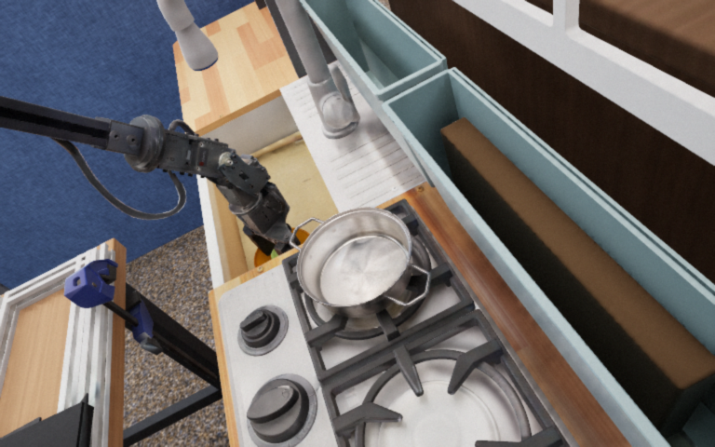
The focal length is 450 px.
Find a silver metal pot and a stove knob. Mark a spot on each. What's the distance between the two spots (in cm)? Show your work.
Silver metal pot: at (370, 247), depth ≈ 40.5 cm
Stove knob: at (289, 413), depth ≈ 33.9 cm
Offset in the image plane ≈ 13.6 cm
Depth offset = 40.5 - 33.9 = 6.6 cm
Total distance = √(offset in the image plane² + depth offset²) = √(13.6² + 6.6²) = 15.1 cm
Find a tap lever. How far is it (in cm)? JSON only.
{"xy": [332, 107], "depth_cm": 51.7}
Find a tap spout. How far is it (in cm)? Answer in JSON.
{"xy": [193, 38], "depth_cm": 47.6}
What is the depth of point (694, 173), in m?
0.347
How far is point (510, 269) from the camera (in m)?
0.200
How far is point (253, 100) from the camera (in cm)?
70.4
